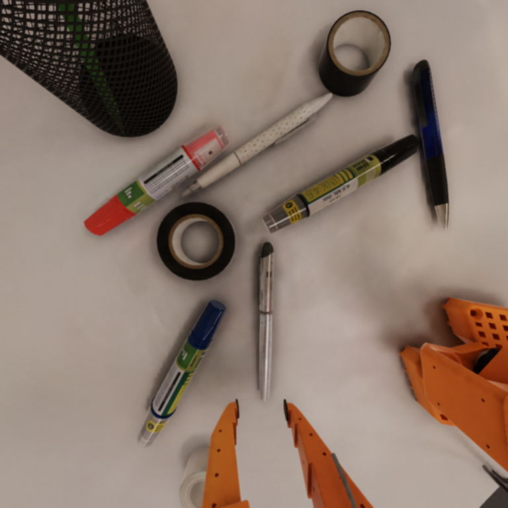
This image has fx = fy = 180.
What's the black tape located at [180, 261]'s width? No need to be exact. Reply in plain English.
I'd put it at 6 cm.
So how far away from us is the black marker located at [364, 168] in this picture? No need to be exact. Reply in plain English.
It's 13 cm away.
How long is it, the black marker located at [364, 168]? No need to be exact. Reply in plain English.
Looks like 10 cm.
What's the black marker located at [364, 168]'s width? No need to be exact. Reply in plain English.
I'd say 2 cm.
